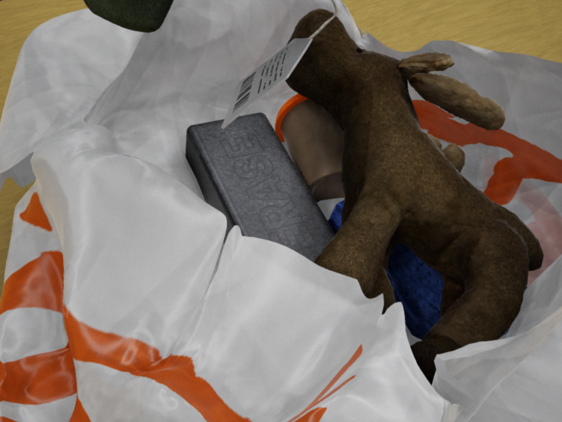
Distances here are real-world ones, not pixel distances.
pixel [540, 262] / pixel [269, 376] distance:
17.7cm
depth order pixel [78, 275] vs pixel [543, 355] - farther:
pixel [543, 355]
camera range to pixel [3, 294]:
35.2cm
camera range to pixel [121, 170]:
32.2cm
point-to-point distance pixel [543, 355]–pixel [3, 294]:
24.5cm
pixel [540, 262] distance from viewpoint:
40.1cm
spatial distance pixel [78, 275] to pixel [121, 170]:
4.5cm
estimated depth of pixel [269, 376]:
28.9cm
